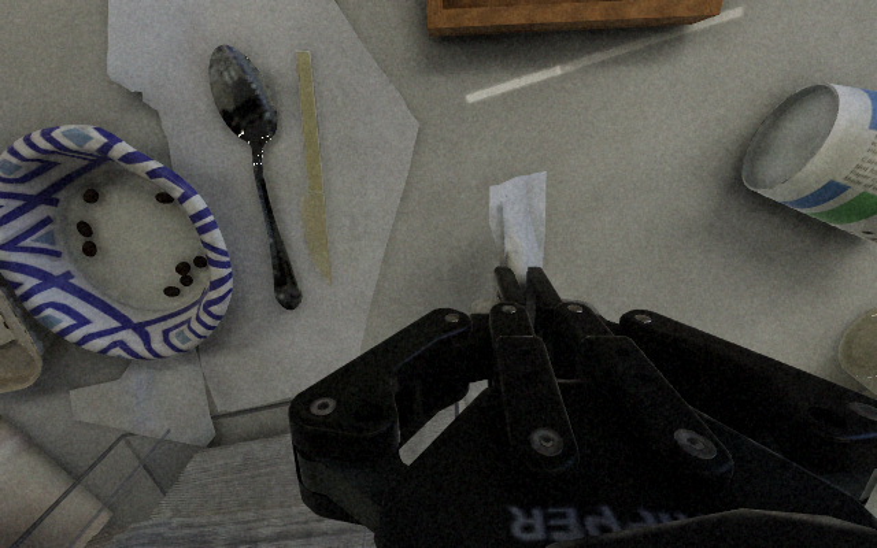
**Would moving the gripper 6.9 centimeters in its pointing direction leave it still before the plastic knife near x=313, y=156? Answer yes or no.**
Yes.

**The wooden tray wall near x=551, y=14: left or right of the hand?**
Right.

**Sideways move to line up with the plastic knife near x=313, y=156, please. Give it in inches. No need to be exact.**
Left 5 inches.

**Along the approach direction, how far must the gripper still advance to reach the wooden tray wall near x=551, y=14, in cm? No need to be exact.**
8 centimeters.

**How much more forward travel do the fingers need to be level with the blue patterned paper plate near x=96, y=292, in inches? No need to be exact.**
4 inches.

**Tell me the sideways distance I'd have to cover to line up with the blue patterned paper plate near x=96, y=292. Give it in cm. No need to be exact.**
Left 28 centimeters.

